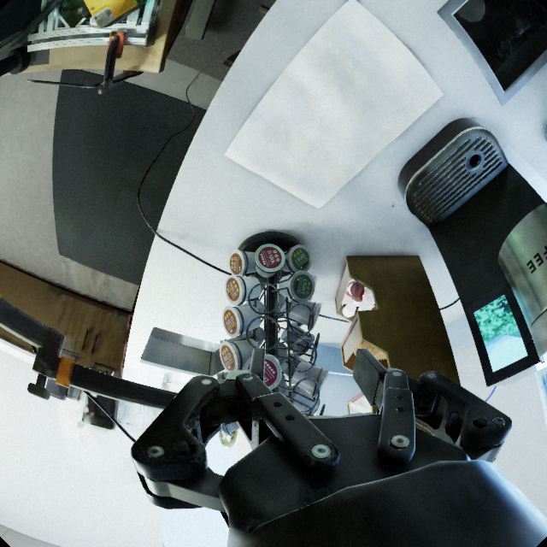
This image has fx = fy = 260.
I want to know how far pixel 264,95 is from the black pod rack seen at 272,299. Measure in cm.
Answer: 33 cm
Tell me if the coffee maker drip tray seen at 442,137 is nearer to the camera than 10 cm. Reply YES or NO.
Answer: NO
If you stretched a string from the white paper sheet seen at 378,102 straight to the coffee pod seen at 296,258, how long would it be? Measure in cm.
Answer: 28 cm
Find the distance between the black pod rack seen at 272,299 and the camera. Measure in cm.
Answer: 46 cm
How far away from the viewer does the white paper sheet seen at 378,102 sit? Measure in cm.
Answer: 28 cm
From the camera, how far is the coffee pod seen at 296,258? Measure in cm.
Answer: 44 cm
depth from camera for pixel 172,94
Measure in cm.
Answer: 94 cm
